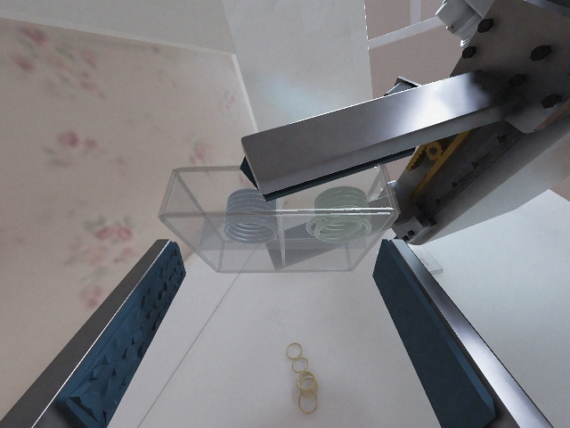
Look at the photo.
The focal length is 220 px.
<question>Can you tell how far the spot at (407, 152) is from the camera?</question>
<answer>7.3 cm.</answer>
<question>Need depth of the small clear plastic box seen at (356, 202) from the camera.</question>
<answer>6.5 cm.</answer>
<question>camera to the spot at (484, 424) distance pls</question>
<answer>4.5 cm.</answer>
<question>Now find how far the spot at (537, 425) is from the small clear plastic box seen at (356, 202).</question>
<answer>5.4 cm.</answer>
